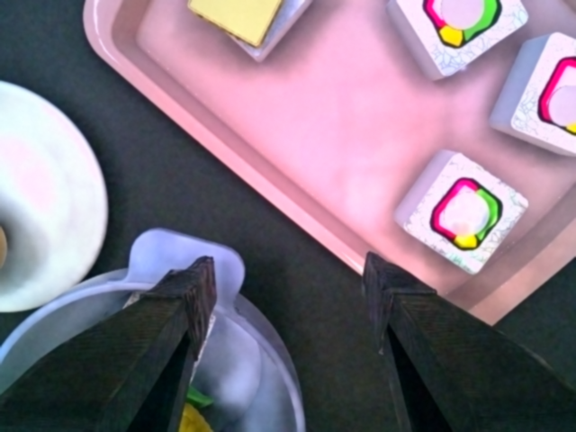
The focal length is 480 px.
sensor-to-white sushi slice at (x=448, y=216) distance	19.3 cm
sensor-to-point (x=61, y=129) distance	19.8 cm
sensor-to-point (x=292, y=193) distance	20.6 cm
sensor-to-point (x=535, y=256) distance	20.9 cm
